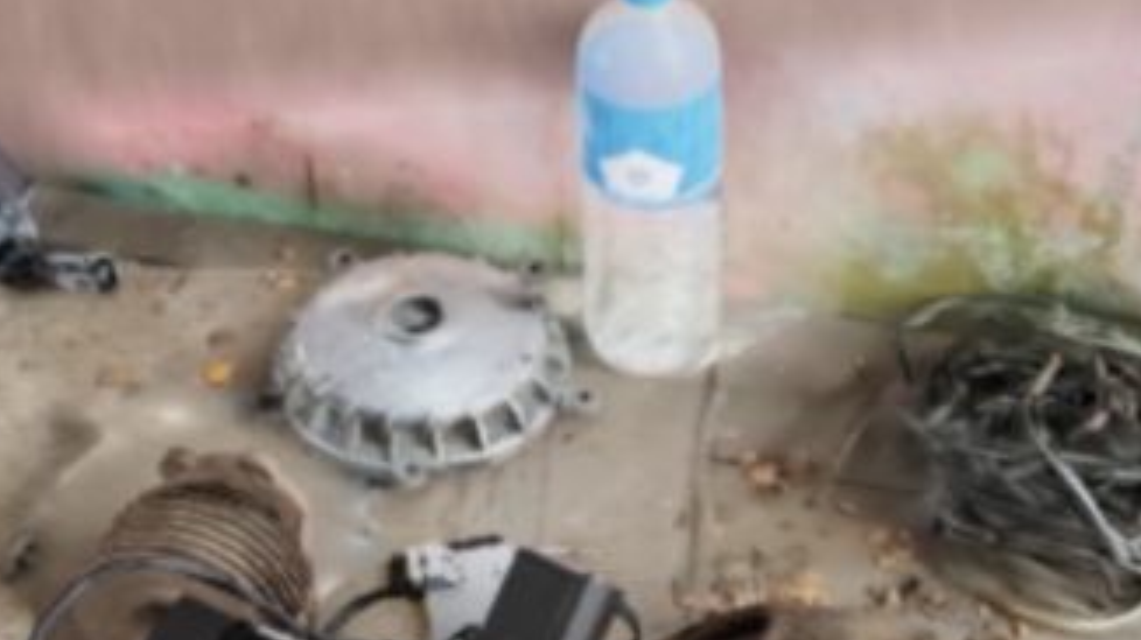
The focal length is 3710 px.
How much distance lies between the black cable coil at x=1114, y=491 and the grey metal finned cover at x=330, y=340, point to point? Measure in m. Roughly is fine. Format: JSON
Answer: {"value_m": 0.5}
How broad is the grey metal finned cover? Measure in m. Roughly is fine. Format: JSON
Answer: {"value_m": 0.2}
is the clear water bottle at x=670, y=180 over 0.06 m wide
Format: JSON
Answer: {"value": true}
